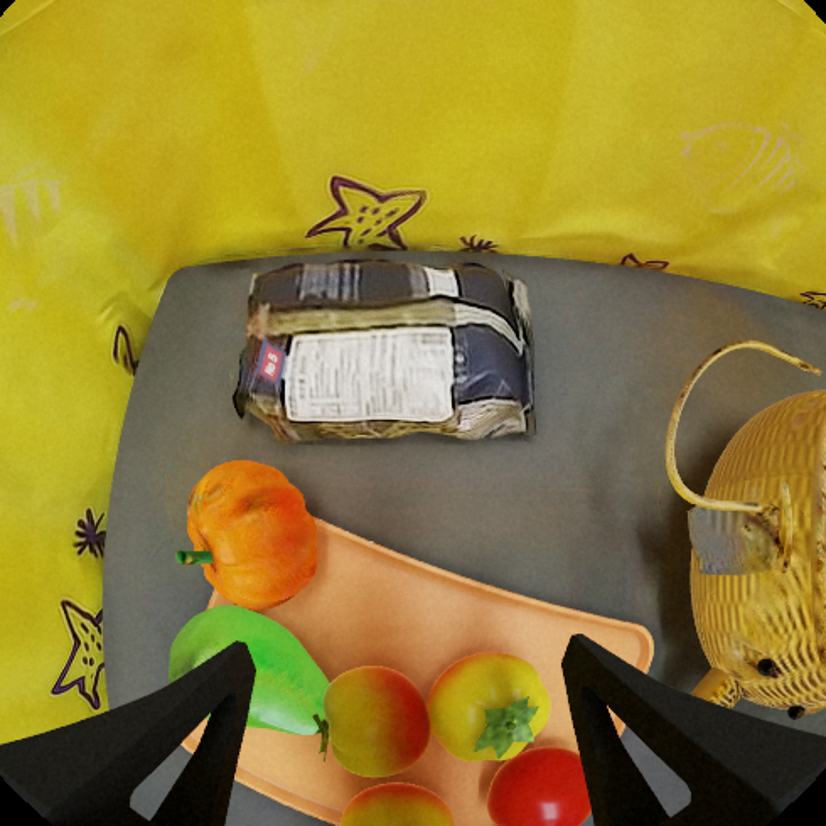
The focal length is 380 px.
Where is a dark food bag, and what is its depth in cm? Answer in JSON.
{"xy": [302, 351], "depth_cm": 22.8}
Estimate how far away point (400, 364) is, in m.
0.230
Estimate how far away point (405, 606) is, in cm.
22.4
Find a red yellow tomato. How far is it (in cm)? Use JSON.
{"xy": [386, 823], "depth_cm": 11.9}
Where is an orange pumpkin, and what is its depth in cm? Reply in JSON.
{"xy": [262, 533], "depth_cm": 16.2}
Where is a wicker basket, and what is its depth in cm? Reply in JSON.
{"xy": [803, 545], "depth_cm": 11.0}
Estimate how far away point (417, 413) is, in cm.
23.2
